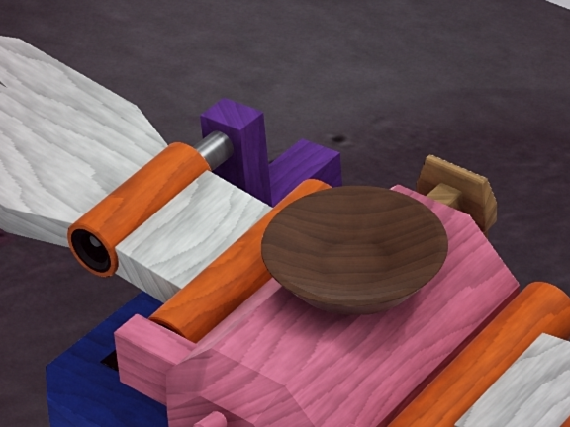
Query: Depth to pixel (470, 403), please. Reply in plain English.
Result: 0.405 m, roughly.
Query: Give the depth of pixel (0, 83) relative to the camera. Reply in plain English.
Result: Its depth is about 0.479 m.
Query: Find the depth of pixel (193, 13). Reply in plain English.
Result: Estimated at 0.820 m.
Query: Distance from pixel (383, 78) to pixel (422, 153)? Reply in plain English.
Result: Around 0.050 m, point to point.
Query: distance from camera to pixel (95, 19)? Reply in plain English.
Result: It's roughly 0.818 m from the lens.
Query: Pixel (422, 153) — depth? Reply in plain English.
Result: About 0.741 m.
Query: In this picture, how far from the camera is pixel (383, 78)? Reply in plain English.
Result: Depth: 0.780 m.
